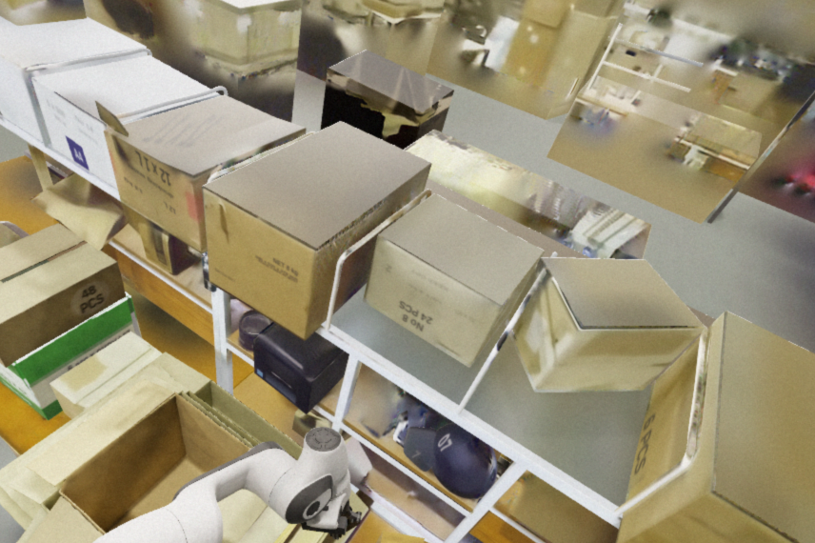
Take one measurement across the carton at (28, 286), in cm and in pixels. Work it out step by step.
Real size ≈ 31.4 cm
Edges: (4, 246), (58, 336)
Size in the image = √((58 - 4)² + (336 - 246)²) = 105 px
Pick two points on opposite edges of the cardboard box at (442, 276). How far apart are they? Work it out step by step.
Real size ≈ 34.1 cm
Edges: (411, 332), (477, 215)
Size in the image = √((477 - 411)² + (332 - 215)²) = 134 px
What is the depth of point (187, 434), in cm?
135.2
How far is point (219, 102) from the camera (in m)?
1.361
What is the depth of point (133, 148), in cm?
111.0
